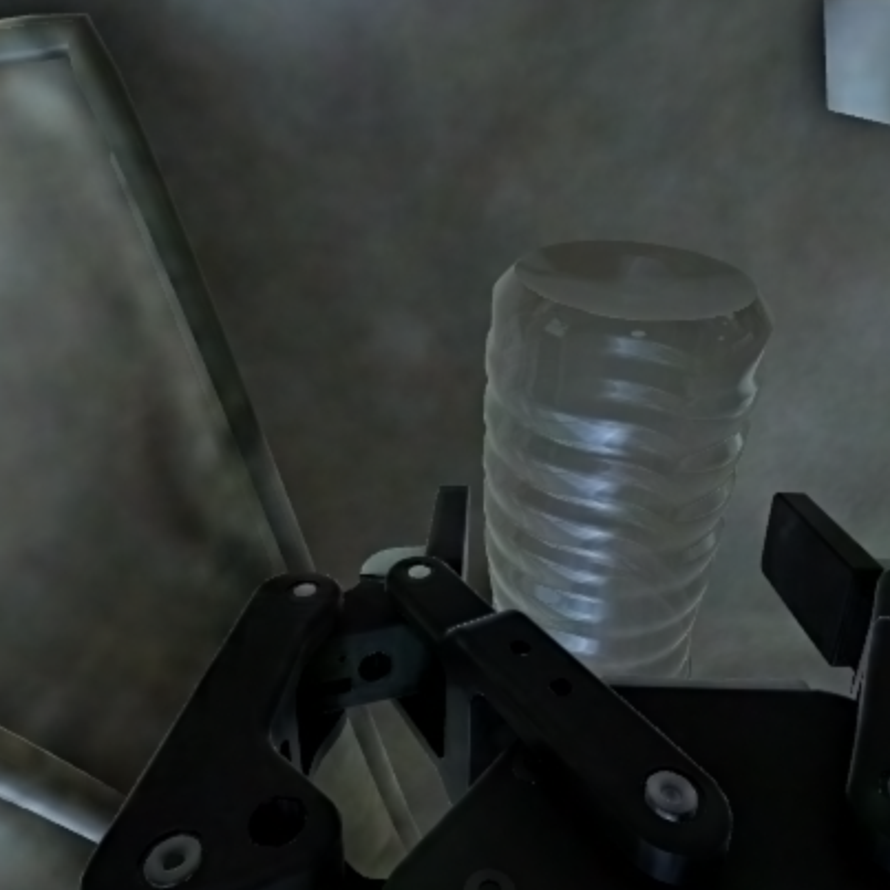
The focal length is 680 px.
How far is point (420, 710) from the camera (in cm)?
11.7
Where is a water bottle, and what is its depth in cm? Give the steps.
Position in the image: (632, 542)
Edges: (485, 434), (735, 480)
Span in the image = √((735 - 485)² + (480 - 434)²) = 254 px
Real span ≈ 5.5 cm
Depth = focal length · real span / span in the image = 680 · 5.5 / 254 = 14.7 cm
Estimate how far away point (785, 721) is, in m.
0.09
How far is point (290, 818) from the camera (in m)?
0.07
